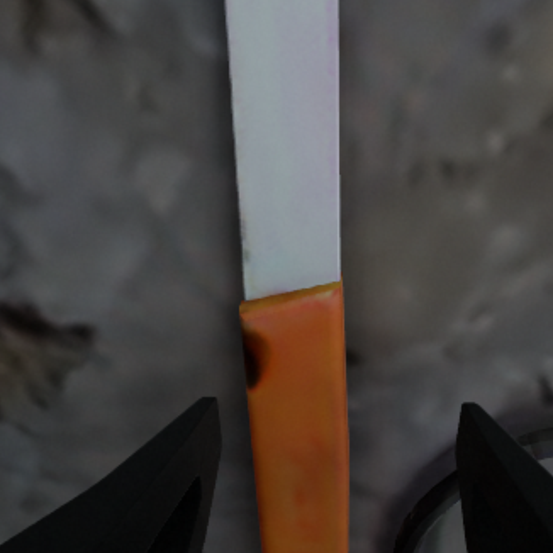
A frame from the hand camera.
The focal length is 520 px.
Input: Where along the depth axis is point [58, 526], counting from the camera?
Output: 6.8 cm
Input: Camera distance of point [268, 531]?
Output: 13.3 cm
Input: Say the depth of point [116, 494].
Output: 7.5 cm
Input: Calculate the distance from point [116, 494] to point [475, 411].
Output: 6.2 cm
